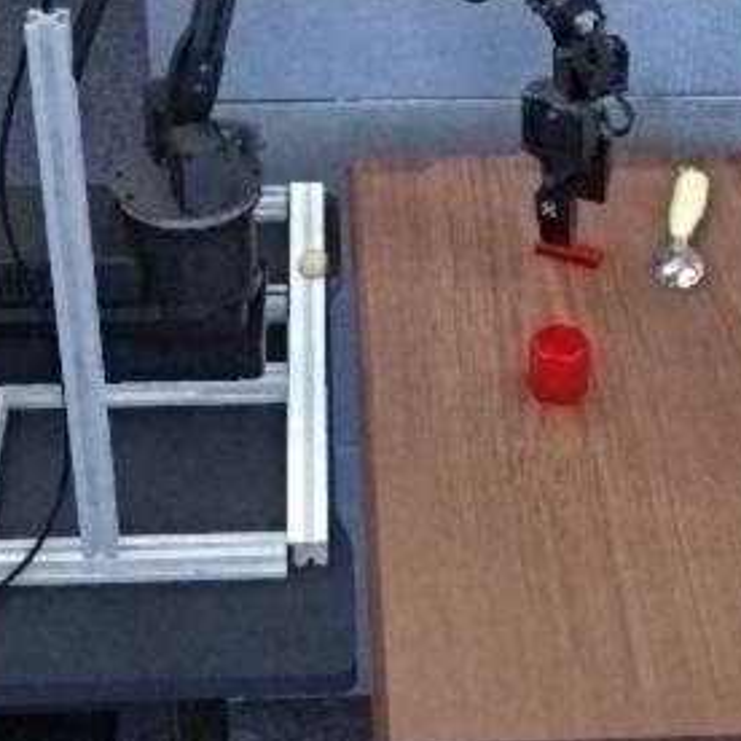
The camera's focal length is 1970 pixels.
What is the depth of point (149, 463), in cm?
127.0
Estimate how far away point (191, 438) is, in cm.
129.0
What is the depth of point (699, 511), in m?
1.216
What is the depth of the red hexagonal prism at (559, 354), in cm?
128.9
